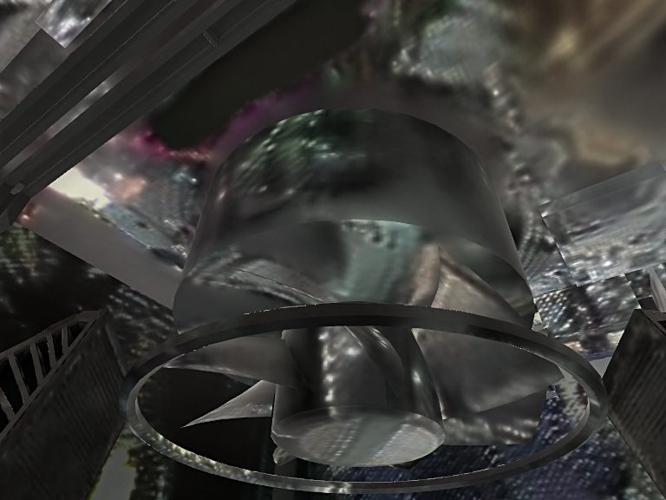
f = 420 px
Along the camera's viewing axis, the black cooling fan at [388, 258] is 8.1 centimetres out.
The point at [144, 307] sits deeper in the scene than the point at [632, 446], by 8.0 centimetres.
Out of the point at [390, 45] and the point at [130, 146], closest to the camera is the point at [390, 45].
